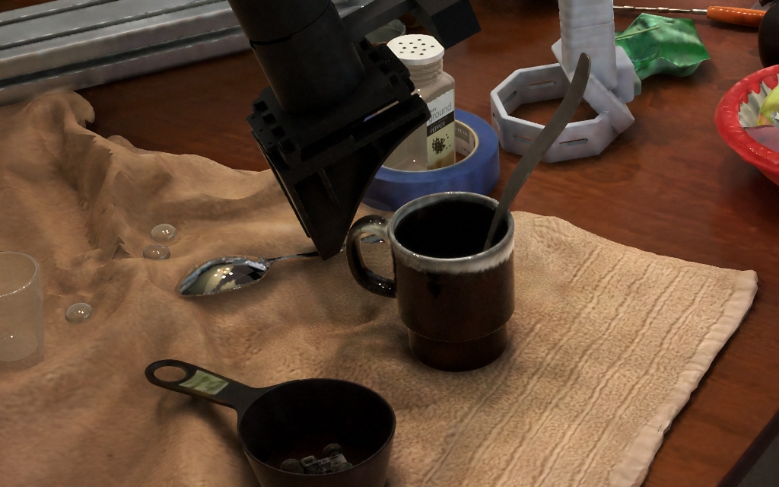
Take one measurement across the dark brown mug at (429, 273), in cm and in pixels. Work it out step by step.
Physical size ≈ 10.4 cm
Edge pixels: (429, 194), (431, 368)
Size in the image = √((431 - 429)² + (368 - 194)²) = 174 px
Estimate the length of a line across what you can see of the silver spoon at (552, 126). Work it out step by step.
Physical size ≈ 12.9 cm
Edge pixels: (484, 244), (591, 60)
Size in the image = √((591 - 484)² + (244 - 60)²) = 213 px
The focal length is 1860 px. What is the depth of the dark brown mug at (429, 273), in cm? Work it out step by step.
Distance from the camera = focal length · physical size / size in the image = 1860 · 10.4 / 174 = 111.2 cm
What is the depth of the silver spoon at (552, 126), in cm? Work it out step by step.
Distance from the camera = focal length · physical size / size in the image = 1860 · 12.9 / 213 = 112.6 cm
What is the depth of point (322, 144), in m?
1.142
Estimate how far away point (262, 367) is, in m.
1.130
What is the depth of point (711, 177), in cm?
127.4
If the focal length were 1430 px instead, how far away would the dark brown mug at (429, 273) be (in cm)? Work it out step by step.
Distance from the camera = focal length · physical size / size in the image = 1430 · 10.4 / 174 = 85.5 cm
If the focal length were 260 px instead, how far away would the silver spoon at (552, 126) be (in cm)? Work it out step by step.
Distance from the camera = focal length · physical size / size in the image = 260 · 12.9 / 213 = 15.7 cm
